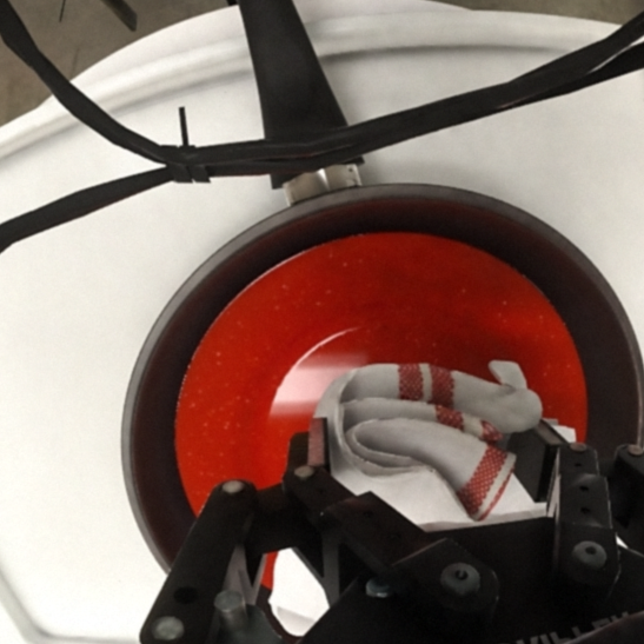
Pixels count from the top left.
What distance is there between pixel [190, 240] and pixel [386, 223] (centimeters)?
Around 11 cm.

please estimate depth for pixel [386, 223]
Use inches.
Around 9 in.

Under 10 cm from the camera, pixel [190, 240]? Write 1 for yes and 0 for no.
0

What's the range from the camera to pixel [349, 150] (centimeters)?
Around 8 cm.

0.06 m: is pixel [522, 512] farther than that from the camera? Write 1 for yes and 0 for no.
1

